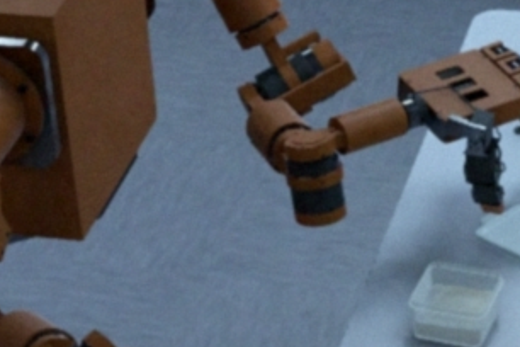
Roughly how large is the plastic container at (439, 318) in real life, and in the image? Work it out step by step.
Actual span: about 10.9 cm
Edges: (411, 296), (497, 311)
Span in the image = sqrt((497 - 411)^2 + (311 - 296)^2) = 87 px
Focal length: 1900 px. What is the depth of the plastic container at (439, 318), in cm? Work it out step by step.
Distance from the camera = focal length * actual span / span in the image = 1900 * 10.9 / 87 = 238.0 cm
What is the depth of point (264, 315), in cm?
373.4
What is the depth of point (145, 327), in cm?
372.1
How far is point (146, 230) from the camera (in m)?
4.015
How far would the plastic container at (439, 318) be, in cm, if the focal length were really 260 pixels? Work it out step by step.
Distance from the camera = focal length * actual span / span in the image = 260 * 10.9 / 87 = 32.6 cm
